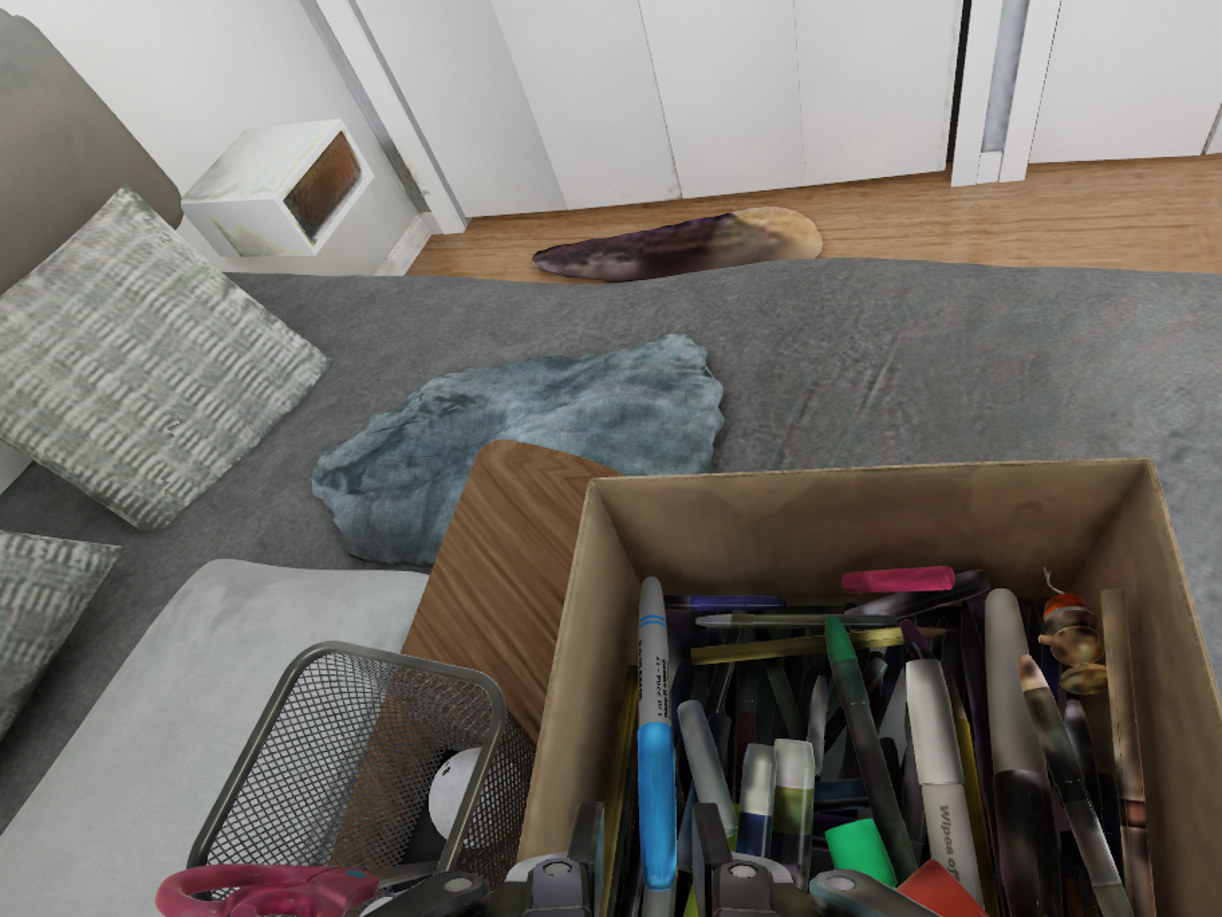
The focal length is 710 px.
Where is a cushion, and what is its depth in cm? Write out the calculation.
Position in the image: (198, 362)
Edges: (41, 466), (213, 265)
Apparent size = sqrt((213 - 41)^2 + (466 - 265)^2) = 265 px
Real size: about 44.5 cm
Depth = focal length * real size / apparent size = 710 * 44.5 / 265 = 119.2 cm
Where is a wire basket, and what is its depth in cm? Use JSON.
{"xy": [424, 838], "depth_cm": 34.3}
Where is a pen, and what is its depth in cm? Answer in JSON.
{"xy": [836, 642], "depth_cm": 29.0}
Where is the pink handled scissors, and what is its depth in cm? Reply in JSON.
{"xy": [322, 886], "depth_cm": 25.1}
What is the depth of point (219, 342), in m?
1.243
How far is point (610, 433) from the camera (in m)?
1.032
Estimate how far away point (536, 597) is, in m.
0.401
